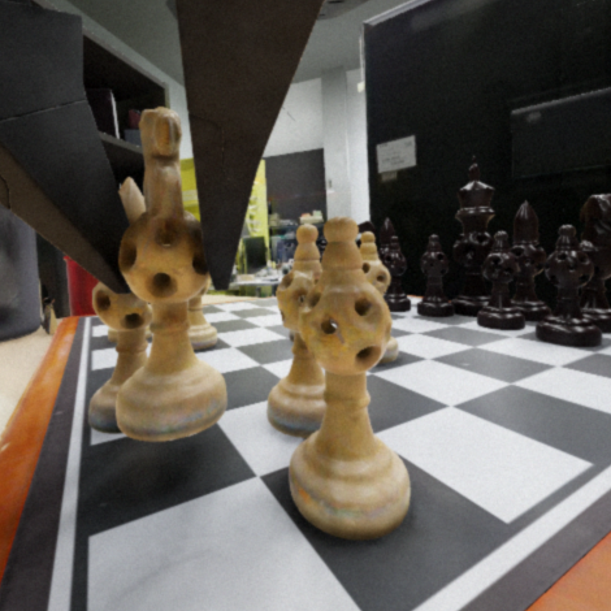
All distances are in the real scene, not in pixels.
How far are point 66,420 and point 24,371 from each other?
0.511 feet

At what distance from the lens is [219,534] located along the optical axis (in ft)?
0.25

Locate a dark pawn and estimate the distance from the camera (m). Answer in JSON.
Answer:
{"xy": [562, 328], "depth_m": 0.216}

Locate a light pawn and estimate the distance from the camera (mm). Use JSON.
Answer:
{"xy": [325, 481], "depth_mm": 79}

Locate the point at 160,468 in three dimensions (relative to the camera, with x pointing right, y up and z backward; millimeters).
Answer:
(-42, -44, -96)

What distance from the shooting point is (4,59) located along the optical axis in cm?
5.0

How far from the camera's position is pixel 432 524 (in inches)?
3.28

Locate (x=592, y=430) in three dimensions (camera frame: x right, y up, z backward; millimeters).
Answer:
(86, -36, -124)

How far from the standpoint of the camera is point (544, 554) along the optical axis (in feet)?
0.26

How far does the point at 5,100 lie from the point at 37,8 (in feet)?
0.10

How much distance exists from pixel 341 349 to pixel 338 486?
0.03 metres

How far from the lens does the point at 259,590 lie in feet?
0.22

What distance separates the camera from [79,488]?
0.09m

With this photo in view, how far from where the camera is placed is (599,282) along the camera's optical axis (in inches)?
9.68

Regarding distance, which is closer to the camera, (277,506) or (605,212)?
(277,506)

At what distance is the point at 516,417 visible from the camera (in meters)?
0.13

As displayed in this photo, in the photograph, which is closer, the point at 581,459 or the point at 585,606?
the point at 585,606

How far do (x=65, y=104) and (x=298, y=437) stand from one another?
0.11 metres

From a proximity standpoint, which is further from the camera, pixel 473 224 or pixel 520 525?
pixel 473 224
